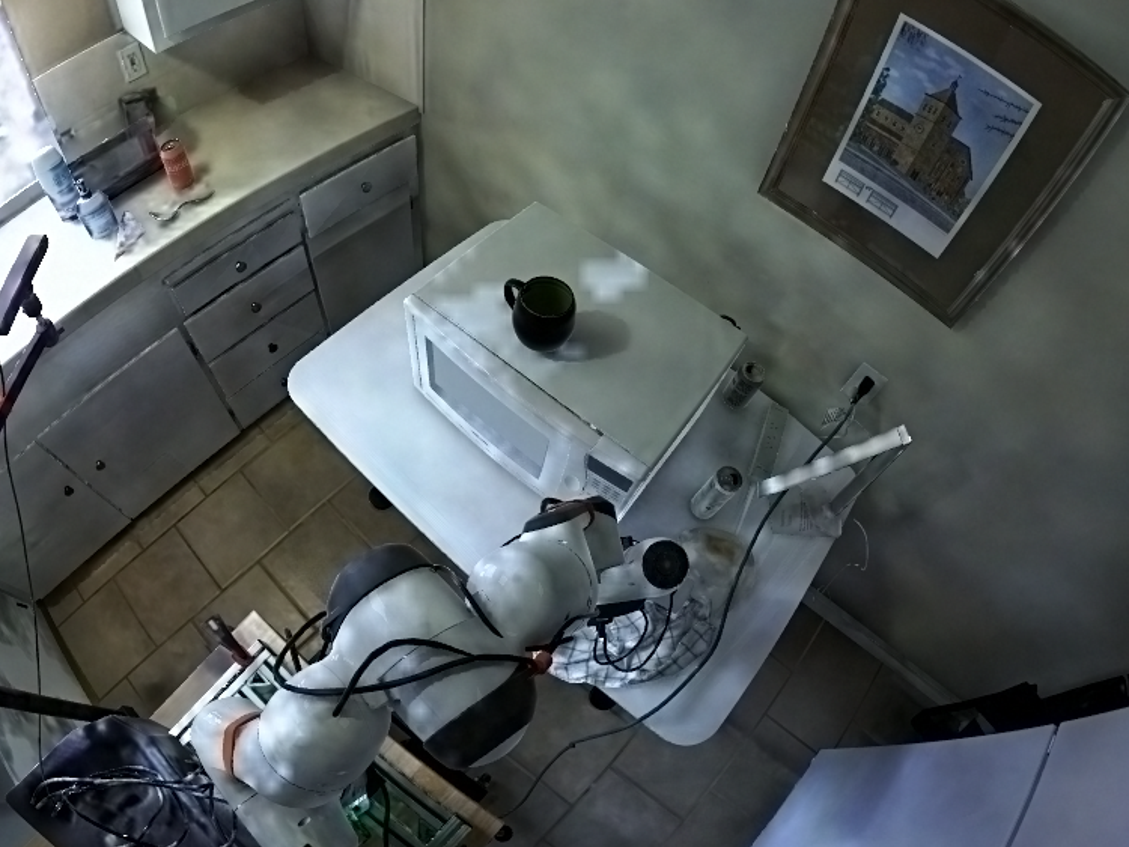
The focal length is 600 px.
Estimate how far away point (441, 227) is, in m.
1.918
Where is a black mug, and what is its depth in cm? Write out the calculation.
Pixel: (550, 319)
Endpoints: (540, 276), (540, 351)
Size in the image = 351 − 276 = 75 px
True size ≈ 12.3 cm
Distance from the camera = focal length × true size ÷ size in the image = 600 × 12.3 ÷ 75 = 98.4 cm
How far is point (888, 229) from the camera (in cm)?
90.1
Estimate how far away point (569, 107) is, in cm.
124.8
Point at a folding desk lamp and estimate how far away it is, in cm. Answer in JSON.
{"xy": [890, 440], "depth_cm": 91.2}
